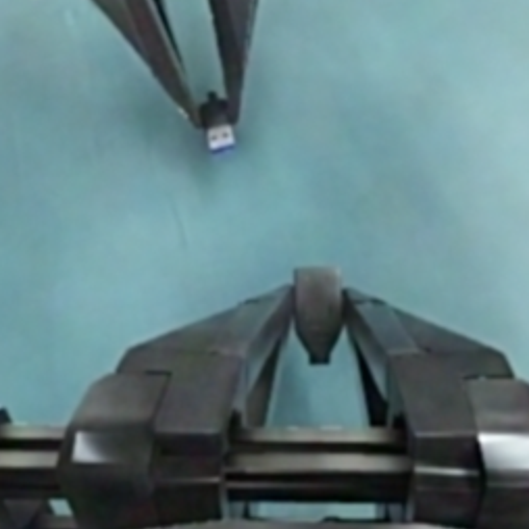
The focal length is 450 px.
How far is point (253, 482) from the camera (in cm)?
8.2
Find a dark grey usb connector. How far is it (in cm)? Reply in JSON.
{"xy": [315, 325], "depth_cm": 15.6}
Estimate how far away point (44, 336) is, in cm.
21.5
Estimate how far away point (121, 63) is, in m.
0.287
